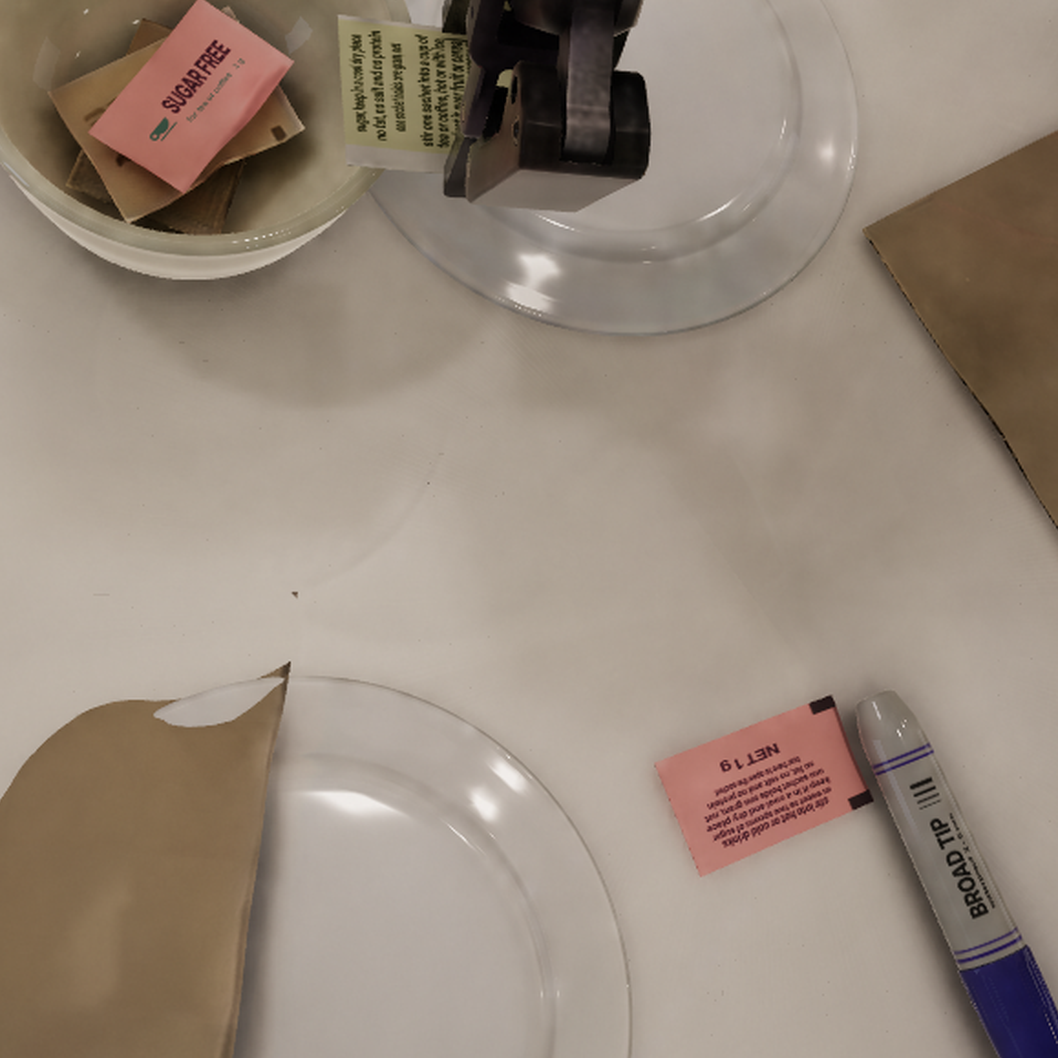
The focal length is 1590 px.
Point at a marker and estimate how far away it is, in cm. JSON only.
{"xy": [940, 861], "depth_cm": 48.1}
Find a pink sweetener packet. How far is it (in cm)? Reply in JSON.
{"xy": [812, 751], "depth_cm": 49.7}
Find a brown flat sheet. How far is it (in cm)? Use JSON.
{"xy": [112, 865], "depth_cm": 43.9}
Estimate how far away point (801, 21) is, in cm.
57.4
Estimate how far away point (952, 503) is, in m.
0.535
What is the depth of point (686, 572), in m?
0.509
